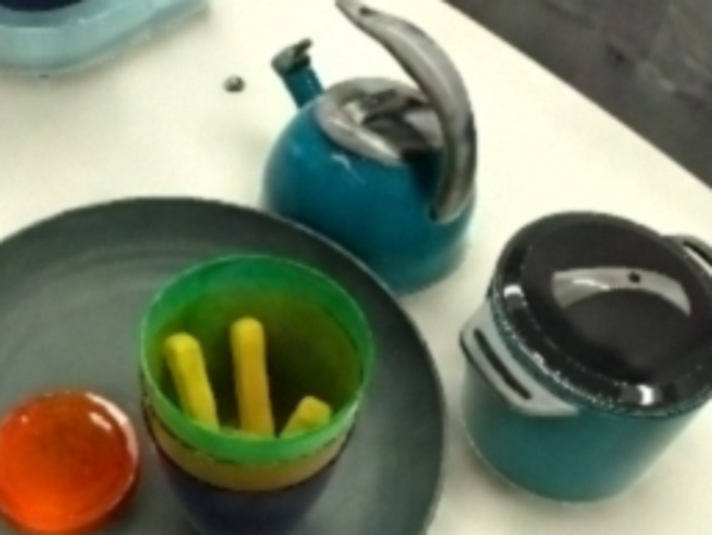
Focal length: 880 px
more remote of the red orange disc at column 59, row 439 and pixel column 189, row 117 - pixel column 189, row 117
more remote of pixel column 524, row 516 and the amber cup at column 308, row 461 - pixel column 524, row 516
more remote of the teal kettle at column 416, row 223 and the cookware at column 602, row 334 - the teal kettle
